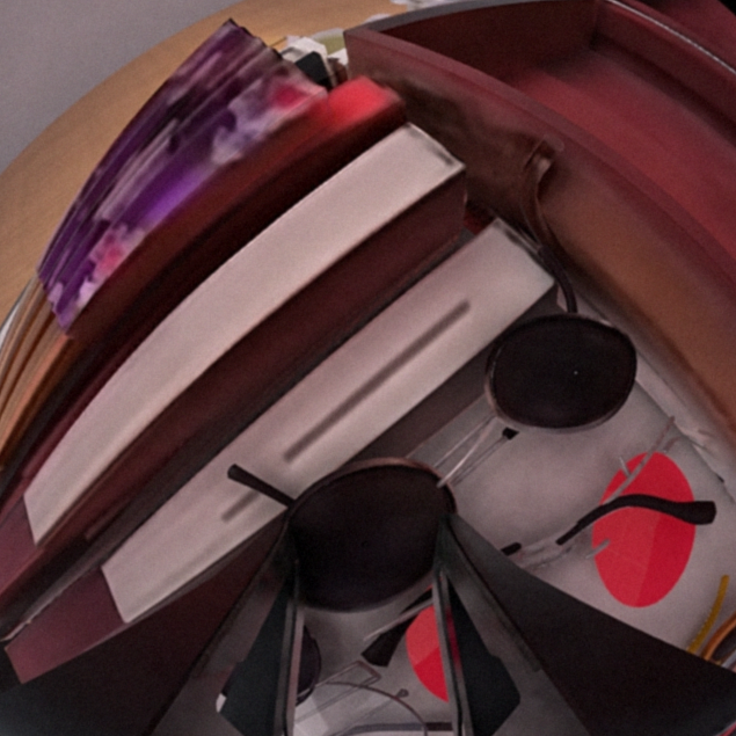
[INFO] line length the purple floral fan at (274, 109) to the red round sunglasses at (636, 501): 0.157 m
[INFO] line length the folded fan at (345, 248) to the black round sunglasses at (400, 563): 0.078 m
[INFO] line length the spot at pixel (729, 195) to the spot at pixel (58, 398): 0.323 m
